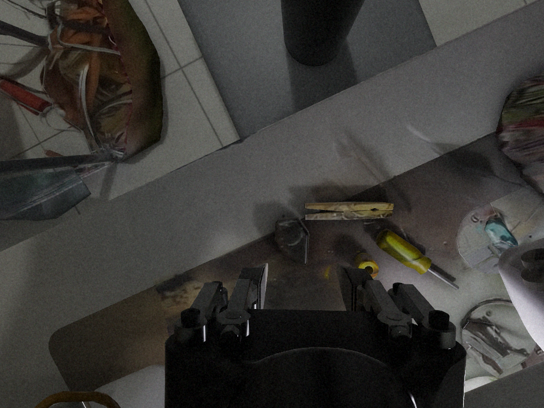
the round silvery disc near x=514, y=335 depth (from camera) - 12.8 in
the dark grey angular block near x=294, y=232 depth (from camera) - 12.4 in
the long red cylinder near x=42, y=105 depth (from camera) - 41.3 in
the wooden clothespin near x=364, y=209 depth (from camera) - 12.2 in
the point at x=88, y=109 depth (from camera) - 39.6 in
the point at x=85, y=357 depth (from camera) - 14.1 in
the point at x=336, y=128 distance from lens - 12.3 in
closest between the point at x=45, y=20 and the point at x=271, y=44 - the point at x=271, y=44
